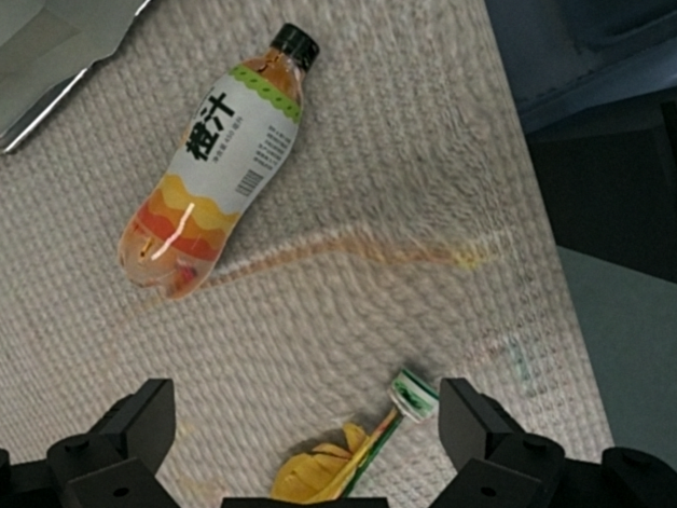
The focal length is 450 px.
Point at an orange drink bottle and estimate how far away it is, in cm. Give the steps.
Location: (213, 195)
Opposite edges: (149, 287), (286, 56)
Span in the image = √((286 − 149)² + (287 − 56)²) = 269 px
True span ≈ 18.2 cm
Distance = focal length × true span / span in the image = 450 × 18.2 / 269 = 30.4 cm
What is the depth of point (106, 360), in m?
0.401
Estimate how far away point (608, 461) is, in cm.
9.3
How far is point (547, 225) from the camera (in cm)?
35.9
